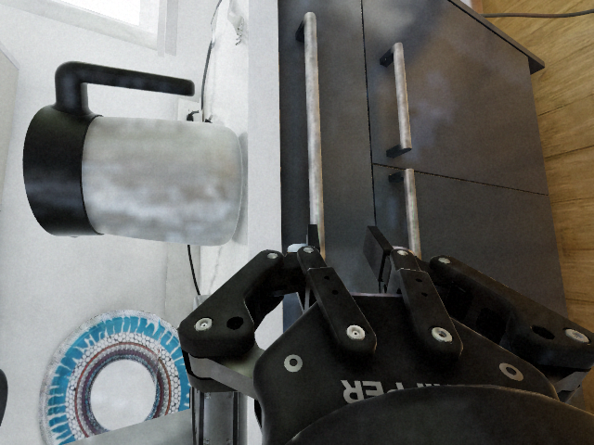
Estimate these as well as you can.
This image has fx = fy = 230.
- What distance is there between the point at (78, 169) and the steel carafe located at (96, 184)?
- 1.7cm
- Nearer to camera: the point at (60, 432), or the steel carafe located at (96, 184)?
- It's the steel carafe located at (96, 184).
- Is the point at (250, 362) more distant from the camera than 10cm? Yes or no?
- no
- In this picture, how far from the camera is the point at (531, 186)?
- Maybe 57.8cm.
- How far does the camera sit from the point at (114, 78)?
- It's about 21.7cm away.
